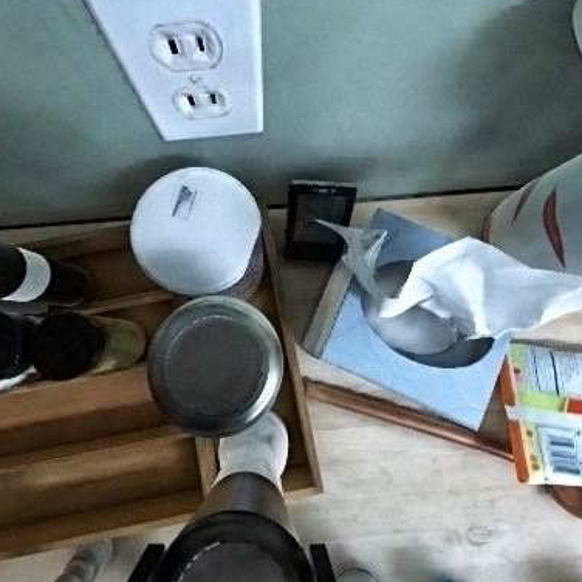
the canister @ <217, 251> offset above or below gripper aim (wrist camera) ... Up 151 mm
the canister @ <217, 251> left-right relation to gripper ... Left
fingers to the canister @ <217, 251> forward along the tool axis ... 46 mm
